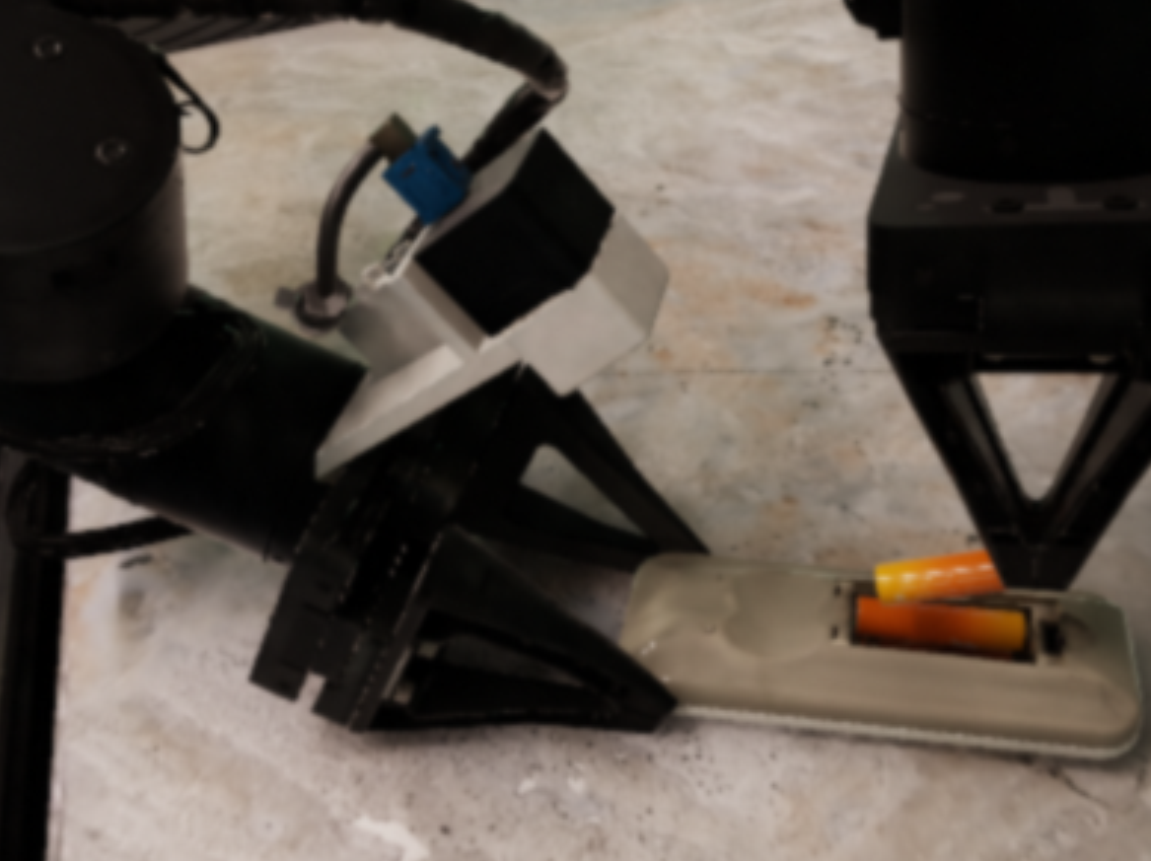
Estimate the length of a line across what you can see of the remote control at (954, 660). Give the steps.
Physical size: about 13.0 cm
Endpoints: (621, 627), (1138, 679)
Size in pixels = sqrt((1138 - 621)^2 + (679 - 627)^2) = 520 px
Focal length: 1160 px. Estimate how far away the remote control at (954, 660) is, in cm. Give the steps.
Distance = focal length * physical size / size in pixels = 1160 * 13.0 / 520 = 29.0 cm
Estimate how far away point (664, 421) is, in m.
0.409
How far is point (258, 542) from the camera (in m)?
0.294
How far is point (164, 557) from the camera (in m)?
0.376
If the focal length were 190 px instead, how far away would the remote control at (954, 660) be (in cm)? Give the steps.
Distance = focal length * physical size / size in pixels = 190 * 13.0 / 520 = 4.8 cm
